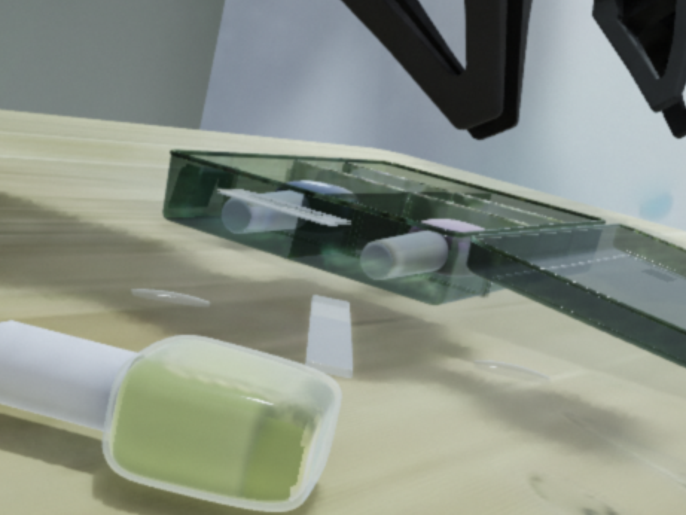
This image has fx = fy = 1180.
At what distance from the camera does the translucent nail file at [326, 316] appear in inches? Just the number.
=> 14.2
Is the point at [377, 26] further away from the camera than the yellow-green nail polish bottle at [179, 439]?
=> yes
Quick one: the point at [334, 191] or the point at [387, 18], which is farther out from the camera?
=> point at [334, 191]
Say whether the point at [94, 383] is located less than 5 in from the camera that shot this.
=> no
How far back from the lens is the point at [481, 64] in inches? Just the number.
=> 13.3
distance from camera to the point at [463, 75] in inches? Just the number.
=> 13.4
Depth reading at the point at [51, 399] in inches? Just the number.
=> 8.5
